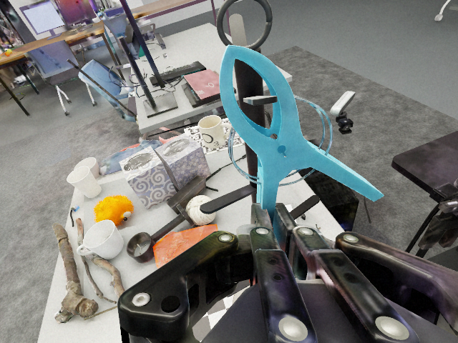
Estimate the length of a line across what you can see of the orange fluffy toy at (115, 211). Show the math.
True size ≈ 11.3 cm
Edge pixels: (93, 211), (133, 211)
Size in pixels = 133 - 93 = 40 px
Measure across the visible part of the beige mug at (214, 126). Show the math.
True size ≈ 12.3 cm
Edge pixels: (211, 115), (221, 146)
Size in pixels = √((221 - 211)² + (146 - 115)²) = 33 px
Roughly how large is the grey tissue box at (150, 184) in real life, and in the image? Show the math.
True size ≈ 17.2 cm
Edge pixels: (135, 153), (160, 203)
Size in pixels = √((160 - 135)² + (203 - 153)²) = 56 px
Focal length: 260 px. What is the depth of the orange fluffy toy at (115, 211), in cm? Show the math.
Depth = focal length · true size / size in pixels = 260 · 11.3 / 40 = 73.5 cm
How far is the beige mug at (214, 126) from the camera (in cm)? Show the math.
Depth = focal length · true size / size in pixels = 260 · 12.3 / 33 = 96.9 cm
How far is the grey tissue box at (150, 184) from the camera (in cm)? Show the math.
Depth = focal length · true size / size in pixels = 260 · 17.2 / 56 = 79.9 cm
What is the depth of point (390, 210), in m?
1.425
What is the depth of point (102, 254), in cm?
67.1
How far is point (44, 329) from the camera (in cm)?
60.1
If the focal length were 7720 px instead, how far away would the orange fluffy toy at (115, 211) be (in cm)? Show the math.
Depth = focal length · true size / size in pixels = 7720 · 11.3 / 40 = 2180.9 cm
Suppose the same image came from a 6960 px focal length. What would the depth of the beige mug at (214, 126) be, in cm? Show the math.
Depth = focal length · true size / size in pixels = 6960 · 12.3 / 33 = 2594.2 cm
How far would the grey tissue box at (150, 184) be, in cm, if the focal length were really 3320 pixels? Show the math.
Depth = focal length · true size / size in pixels = 3320 · 17.2 / 56 = 1019.7 cm
